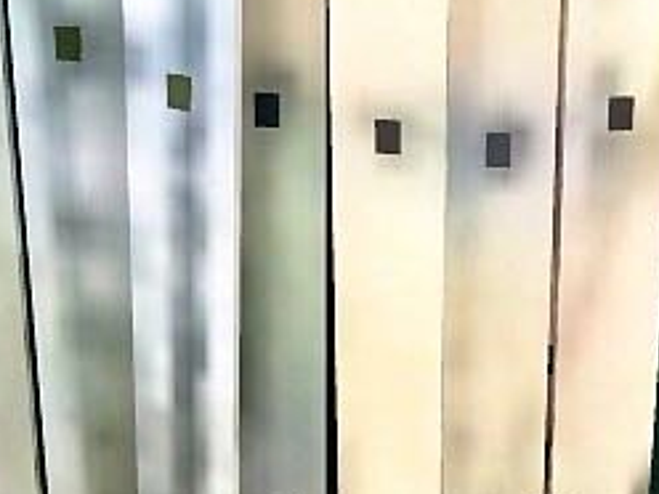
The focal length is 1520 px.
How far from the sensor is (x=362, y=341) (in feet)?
0.420

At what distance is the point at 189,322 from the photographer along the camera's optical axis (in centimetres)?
12.9

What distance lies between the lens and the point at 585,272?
12.4cm

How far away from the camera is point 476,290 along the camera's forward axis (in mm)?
127

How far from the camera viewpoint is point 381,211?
0.122 metres

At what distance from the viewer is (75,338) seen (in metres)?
0.136

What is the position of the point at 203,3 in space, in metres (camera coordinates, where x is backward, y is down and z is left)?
(-0.116, -0.018, 0.009)

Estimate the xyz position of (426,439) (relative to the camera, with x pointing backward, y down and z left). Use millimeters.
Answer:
(-131, 17, -8)

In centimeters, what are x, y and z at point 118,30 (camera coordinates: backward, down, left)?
(-12.3, -1.7, 1.6)

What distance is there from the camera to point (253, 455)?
0.136m

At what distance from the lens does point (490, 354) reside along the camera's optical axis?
12.9cm

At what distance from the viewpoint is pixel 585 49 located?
11.6 centimetres
